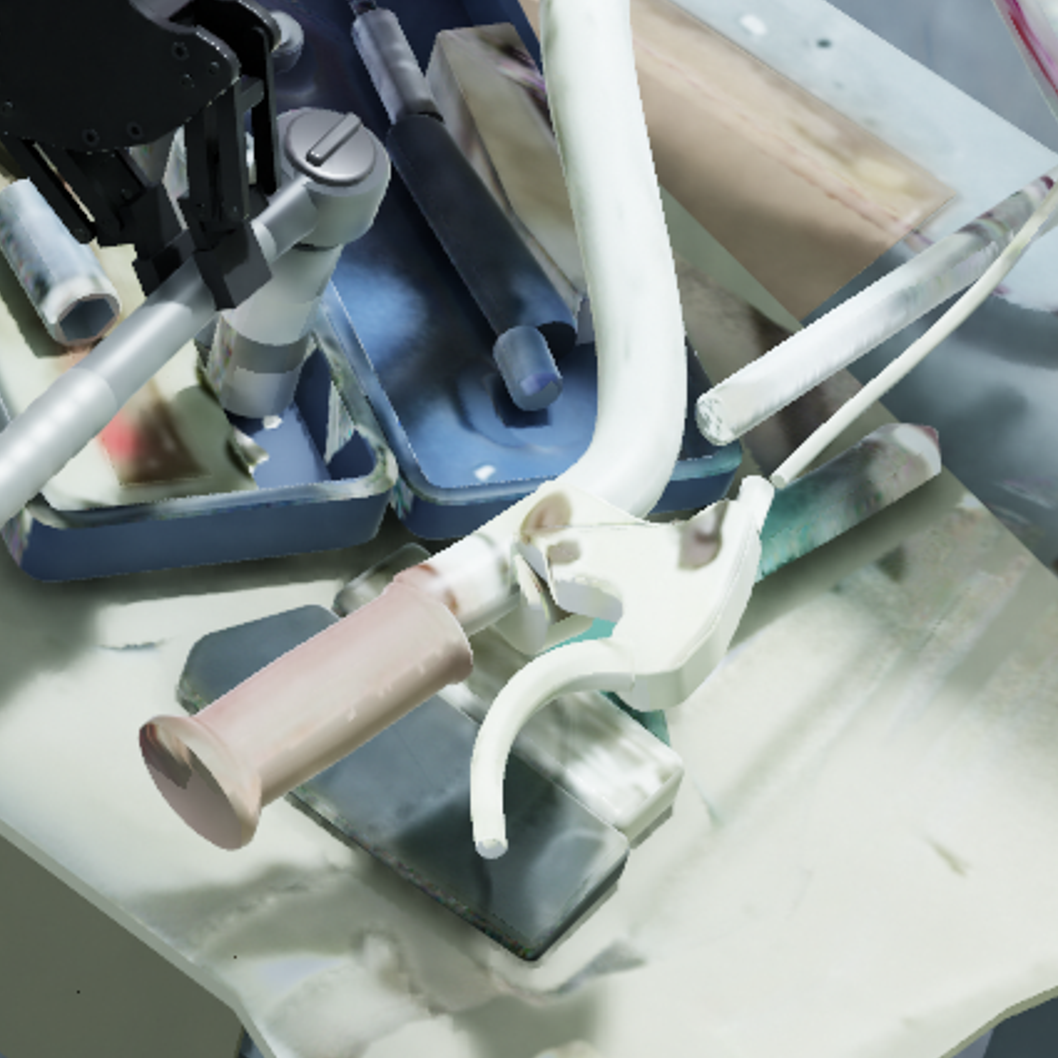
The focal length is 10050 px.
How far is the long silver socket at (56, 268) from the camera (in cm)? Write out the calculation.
Actual size ≈ 4.9 cm
Opposite edges: (8, 184), (97, 338)
Size in the image = √((97 - 8)² + (338 - 184)²) = 178 px
Depth = focal length · actual size / size in the image = 10050 · 4.9 / 178 = 276.7 cm
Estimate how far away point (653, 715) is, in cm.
262.3
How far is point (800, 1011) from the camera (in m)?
2.574
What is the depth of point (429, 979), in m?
2.556
